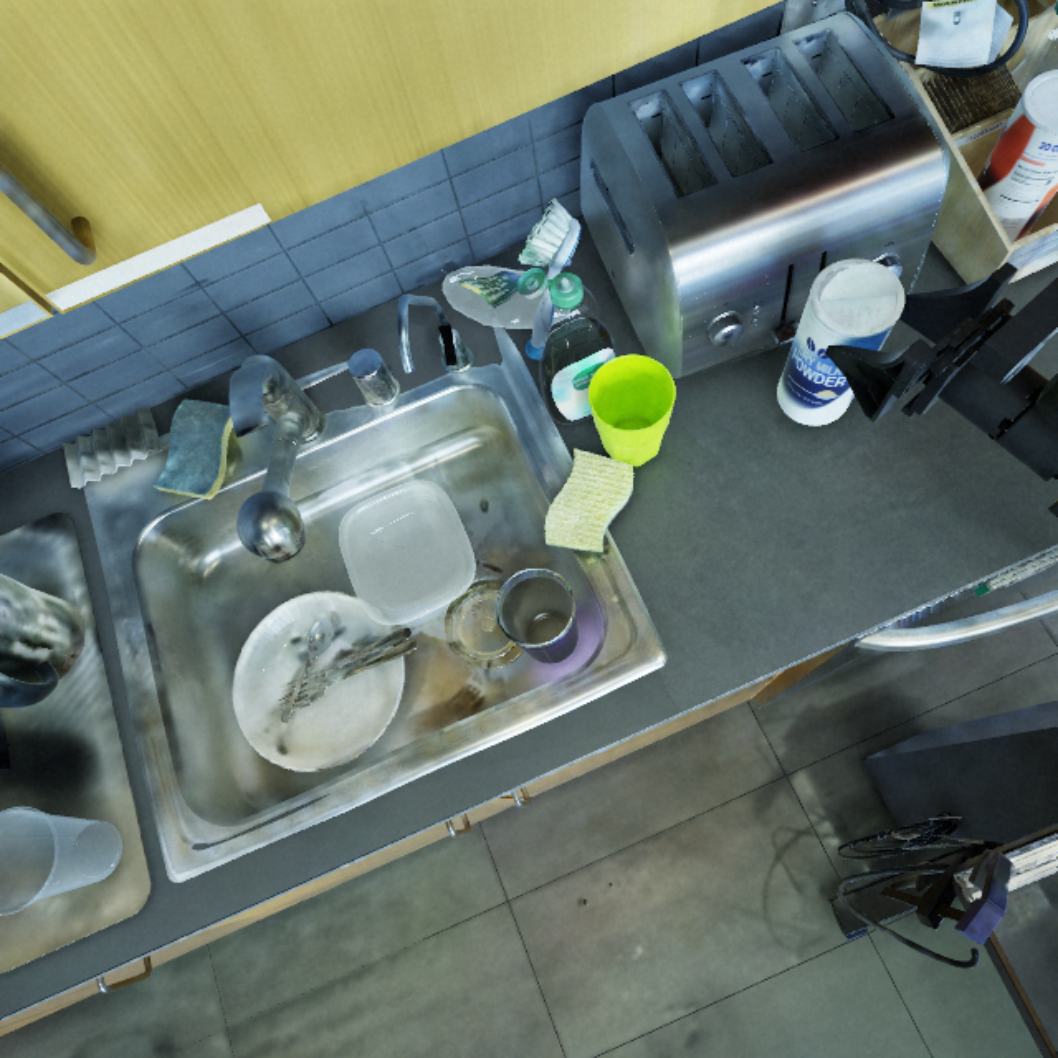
What would you say the width of the tumbler at x=551, y=604 is in m? Just the number.
0.082

In terms of distance to the camera, which is greater: the silver toaster or the white plate?
white plate

How far back from the lens is the dish soap bottle at x=564, y=381 in m? Just the number.
0.794

I want to know how far the tumbler at x=551, y=604 is from the camera. (Unit: m) Just the number.
0.916

